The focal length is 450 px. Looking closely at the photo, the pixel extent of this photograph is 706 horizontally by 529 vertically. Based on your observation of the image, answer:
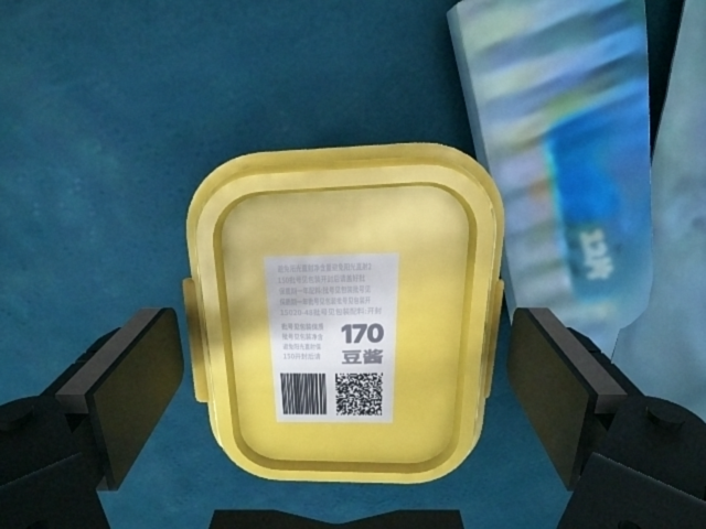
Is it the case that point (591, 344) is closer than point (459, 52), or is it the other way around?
point (591, 344)

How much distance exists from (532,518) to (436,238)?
0.179 meters

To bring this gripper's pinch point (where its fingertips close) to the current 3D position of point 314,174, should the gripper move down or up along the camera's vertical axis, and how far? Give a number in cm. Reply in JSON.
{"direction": "up", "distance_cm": 3.7}

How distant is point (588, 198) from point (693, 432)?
9.2 cm

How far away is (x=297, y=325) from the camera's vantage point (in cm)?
11.2

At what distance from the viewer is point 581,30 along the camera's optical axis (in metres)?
0.126

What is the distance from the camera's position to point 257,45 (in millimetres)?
140

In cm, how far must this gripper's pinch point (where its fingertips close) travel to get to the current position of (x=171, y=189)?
8.3

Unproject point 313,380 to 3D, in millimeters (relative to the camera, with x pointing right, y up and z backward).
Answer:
(-10, -31, -118)

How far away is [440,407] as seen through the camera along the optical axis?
0.398 ft

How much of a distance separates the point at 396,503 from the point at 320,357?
13.1cm

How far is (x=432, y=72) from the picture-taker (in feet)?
0.469

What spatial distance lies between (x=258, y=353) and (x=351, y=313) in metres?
0.027

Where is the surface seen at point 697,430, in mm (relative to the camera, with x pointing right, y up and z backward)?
(52, -25, -67)

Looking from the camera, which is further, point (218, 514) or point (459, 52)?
point (459, 52)

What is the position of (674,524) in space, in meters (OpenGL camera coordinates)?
(0.034, -0.027, -0.047)

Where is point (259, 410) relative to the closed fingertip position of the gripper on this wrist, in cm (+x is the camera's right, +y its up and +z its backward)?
(-2.3, -2.2, -0.1)

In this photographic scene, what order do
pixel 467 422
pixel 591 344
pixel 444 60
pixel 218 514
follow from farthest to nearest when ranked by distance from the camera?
1. pixel 444 60
2. pixel 467 422
3. pixel 591 344
4. pixel 218 514

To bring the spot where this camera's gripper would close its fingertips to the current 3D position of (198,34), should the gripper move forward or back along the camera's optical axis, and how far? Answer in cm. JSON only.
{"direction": "forward", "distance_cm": 1.8}

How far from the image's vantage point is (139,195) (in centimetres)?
15.7

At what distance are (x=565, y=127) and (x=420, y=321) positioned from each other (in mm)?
76

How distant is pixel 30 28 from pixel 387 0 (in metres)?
0.111

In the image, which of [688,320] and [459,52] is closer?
[459,52]

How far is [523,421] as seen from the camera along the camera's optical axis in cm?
19.2

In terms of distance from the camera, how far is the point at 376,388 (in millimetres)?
119

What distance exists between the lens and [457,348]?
115 millimetres

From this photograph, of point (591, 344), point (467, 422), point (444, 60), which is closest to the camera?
point (591, 344)
